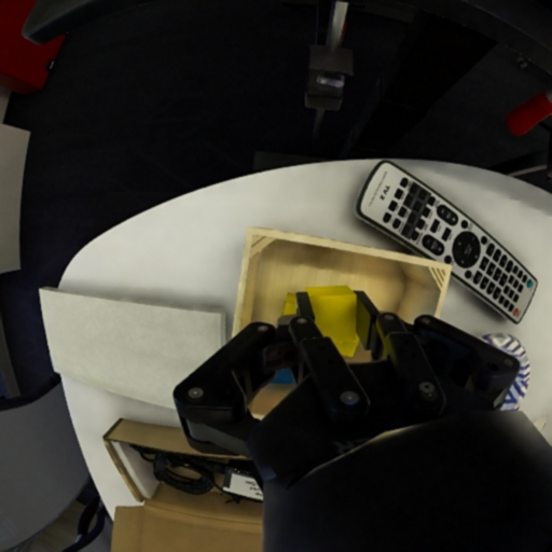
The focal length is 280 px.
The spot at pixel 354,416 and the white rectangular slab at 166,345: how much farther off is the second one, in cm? Approximately 16.3 cm.
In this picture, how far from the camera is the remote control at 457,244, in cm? It's 18.4 cm away.
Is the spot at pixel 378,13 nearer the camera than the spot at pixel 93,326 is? Nope
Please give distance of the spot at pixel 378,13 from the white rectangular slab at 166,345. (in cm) Best guess: 132.2 cm.
